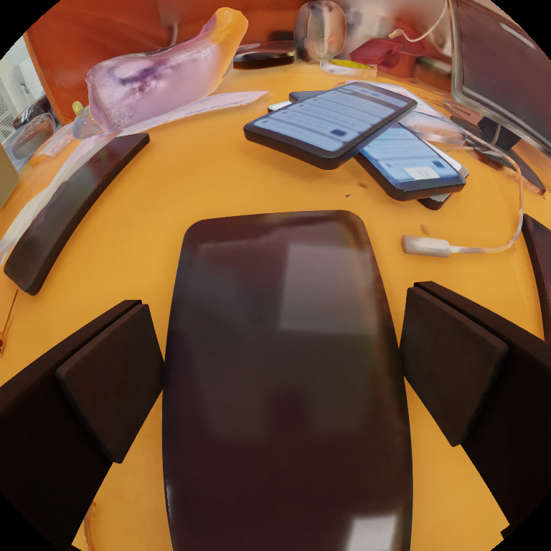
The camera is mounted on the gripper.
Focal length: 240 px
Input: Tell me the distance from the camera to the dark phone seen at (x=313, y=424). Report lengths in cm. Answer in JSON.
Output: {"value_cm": 5.7}
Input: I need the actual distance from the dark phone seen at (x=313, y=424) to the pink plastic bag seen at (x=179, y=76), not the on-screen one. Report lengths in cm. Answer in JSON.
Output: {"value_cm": 28.3}
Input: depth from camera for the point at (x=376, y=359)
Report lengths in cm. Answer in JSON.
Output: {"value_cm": 6.5}
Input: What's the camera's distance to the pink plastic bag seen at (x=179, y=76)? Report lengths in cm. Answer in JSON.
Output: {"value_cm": 16.7}
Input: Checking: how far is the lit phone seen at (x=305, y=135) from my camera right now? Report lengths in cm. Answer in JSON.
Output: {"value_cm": 11.7}
